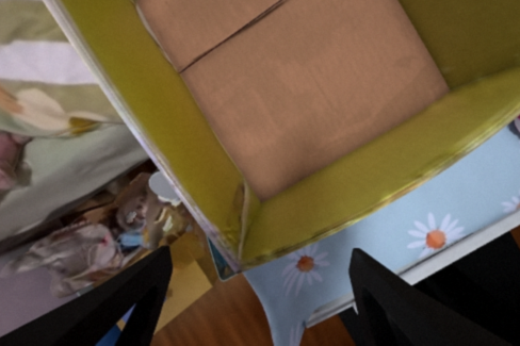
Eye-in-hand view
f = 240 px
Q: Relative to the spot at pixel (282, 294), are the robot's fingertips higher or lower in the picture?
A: higher
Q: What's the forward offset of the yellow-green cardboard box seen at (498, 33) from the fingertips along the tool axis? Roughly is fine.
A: 11 centimeters
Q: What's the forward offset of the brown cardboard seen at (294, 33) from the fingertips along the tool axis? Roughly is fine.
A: 20 centimeters
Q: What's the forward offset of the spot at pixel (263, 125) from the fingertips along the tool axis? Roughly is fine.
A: 17 centimeters
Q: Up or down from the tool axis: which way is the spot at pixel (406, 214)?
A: down
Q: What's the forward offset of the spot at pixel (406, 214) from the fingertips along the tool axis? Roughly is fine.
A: 14 centimeters
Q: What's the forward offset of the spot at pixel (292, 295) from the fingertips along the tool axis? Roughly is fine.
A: 11 centimeters
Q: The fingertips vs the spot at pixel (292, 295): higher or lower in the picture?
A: higher
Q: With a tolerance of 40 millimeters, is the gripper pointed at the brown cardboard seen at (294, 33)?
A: no
